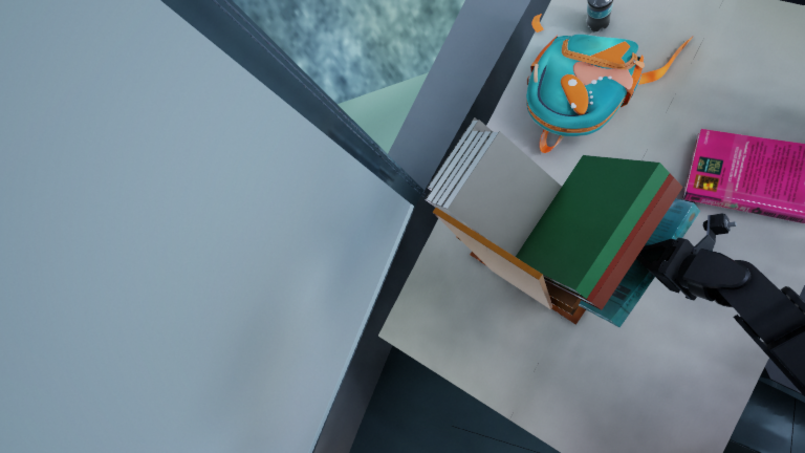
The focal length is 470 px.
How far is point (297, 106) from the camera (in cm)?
94.7
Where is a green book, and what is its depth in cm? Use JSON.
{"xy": [605, 219], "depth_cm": 73.3}
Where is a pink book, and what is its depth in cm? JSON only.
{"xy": [771, 191], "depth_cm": 101.6}
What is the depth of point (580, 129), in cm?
110.2
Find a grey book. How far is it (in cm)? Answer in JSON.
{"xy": [486, 193], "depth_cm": 81.0}
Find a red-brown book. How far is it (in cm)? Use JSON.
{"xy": [619, 254], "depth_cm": 71.9}
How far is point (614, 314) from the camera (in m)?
0.800
